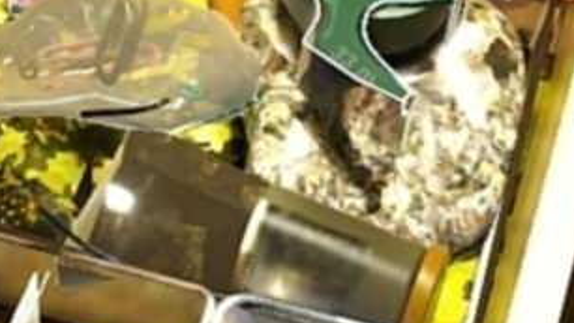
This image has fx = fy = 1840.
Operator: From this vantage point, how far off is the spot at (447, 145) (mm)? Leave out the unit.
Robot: 590
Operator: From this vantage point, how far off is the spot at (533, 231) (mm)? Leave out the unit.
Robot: 466
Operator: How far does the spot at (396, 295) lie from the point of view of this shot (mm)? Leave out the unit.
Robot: 551
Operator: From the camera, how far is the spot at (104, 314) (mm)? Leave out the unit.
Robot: 576
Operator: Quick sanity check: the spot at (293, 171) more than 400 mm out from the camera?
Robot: yes
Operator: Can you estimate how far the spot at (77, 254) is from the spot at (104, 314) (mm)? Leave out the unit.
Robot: 34
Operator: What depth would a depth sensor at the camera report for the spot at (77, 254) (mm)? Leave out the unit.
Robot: 549
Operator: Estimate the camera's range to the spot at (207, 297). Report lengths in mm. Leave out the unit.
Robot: 543
